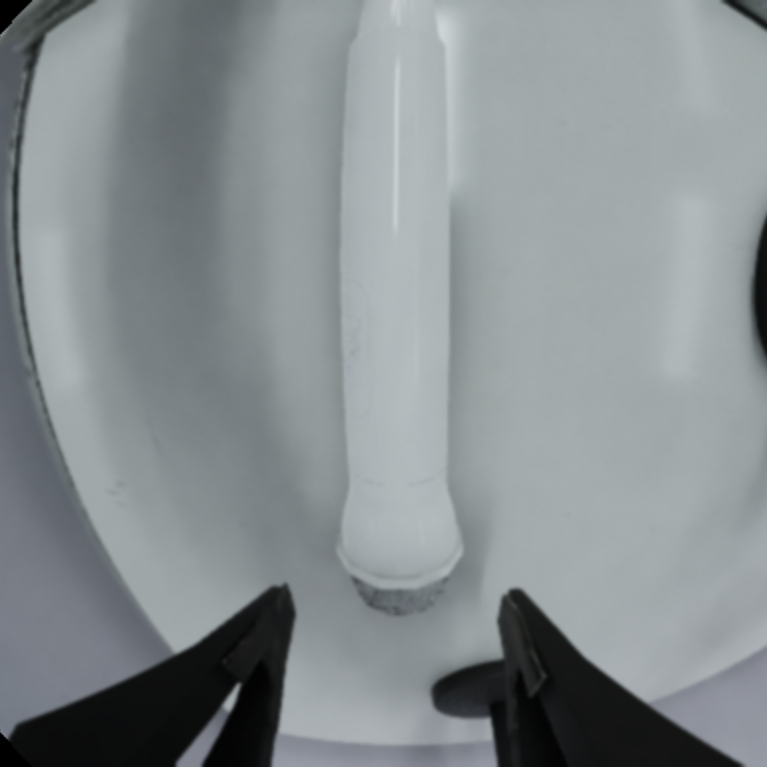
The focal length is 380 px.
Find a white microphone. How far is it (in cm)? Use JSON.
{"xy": [378, 290], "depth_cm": 9.8}
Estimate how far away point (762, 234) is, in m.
0.120
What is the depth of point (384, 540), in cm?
11.8
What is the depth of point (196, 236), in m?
0.123
